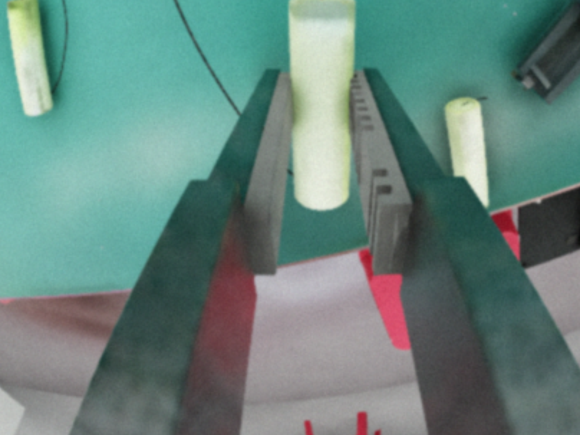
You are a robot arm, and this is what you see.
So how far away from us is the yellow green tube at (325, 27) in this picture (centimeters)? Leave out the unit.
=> 7.1
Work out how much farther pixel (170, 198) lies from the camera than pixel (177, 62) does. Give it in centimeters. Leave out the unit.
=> 4.1
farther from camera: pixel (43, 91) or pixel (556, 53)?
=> pixel (43, 91)
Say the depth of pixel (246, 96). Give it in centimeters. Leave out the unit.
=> 14.9
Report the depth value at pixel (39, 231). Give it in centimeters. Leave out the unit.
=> 20.8
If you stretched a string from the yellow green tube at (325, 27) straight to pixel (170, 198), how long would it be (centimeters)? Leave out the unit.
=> 13.2
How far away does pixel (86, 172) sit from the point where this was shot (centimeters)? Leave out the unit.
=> 17.8
